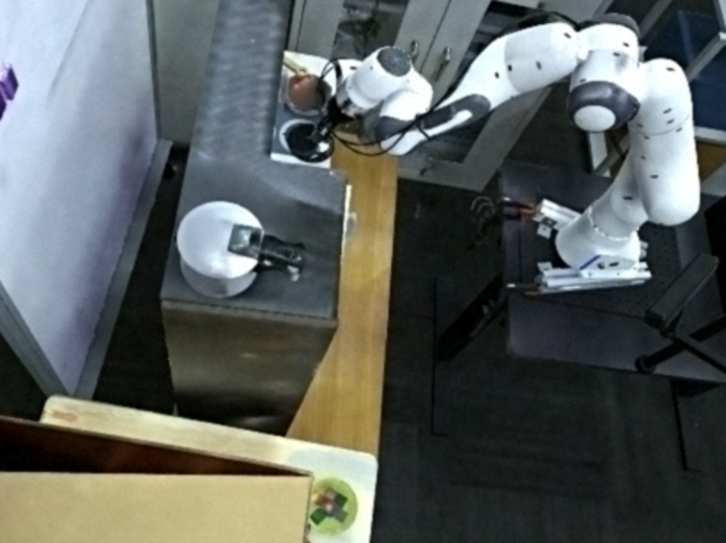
How far away does the green bowl near <345, 490> sit from the point where this was shot? Report lengths in meters. -> 1.43 m
Is it pixel <628, 249> or pixel <400, 47> that's closer to the camera? -> pixel <628, 249>
How far off is pixel <160, 494> from whoever took this picture? Report lengths in meters. -> 1.06 m
Length of the straight line joining the green bowl near <345, 490> and pixel <396, 102>? Report lengths in meters. -> 0.85 m
